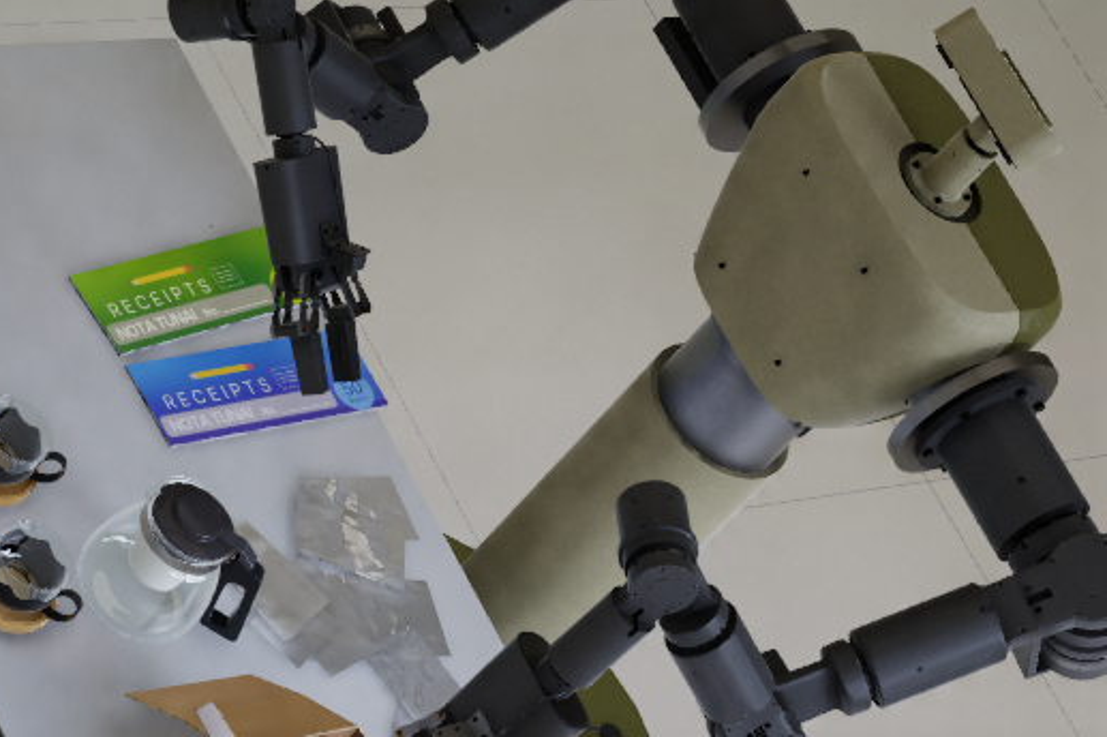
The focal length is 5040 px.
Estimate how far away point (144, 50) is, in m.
4.97
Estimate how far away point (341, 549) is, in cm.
468.5
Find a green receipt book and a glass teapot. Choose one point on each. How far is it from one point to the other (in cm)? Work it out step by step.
Green receipt book: pixel (185, 301), depth ≈ 477.7 cm
Glass teapot: pixel (176, 581), depth ≈ 442.3 cm
Offset in the image plane ≈ 25.0 cm
Depth offset = 477.7 − 442.3 = 35.4 cm
Total distance = √(offset in the image plane² + depth offset²) = √(25.0² + 35.4²) = 43.3 cm
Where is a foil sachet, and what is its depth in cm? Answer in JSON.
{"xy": [422, 688], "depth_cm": 463.2}
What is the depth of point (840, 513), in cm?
633.6
